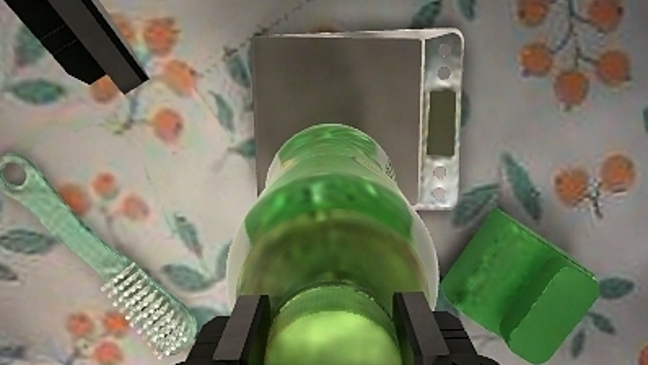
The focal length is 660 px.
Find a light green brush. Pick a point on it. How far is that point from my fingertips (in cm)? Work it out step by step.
Where the fingertips would meet: pixel (332, 343), depth ≈ 15.1 cm
Light green brush: pixel (158, 310), depth ≈ 41.6 cm
Forward = object depth - fingertip depth = 41.6 - 15.1 = 26.5 cm
Right of the fingertips ≈ -11.0 cm
Down from the fingertips ≈ 2.4 cm
Distance = sqrt(forward^2 + right^2 + down^2) = sqrt(26.5^2 + (-11.0)^2 + 2.4^2) = 28.8 cm
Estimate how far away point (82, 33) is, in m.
0.131
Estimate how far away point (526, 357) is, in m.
0.376
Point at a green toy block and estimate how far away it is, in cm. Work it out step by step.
Pixel: (502, 282)
Edges: (467, 246), (574, 328)
Size in pixels = sqrt((574 - 467)^2 + (328 - 246)^2) = 135 px
Physical size ≈ 8.1 cm
Depth = focal length * physical size / size in pixels = 660 * 8.1 / 135 = 39.6 cm
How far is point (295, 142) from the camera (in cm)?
30.2
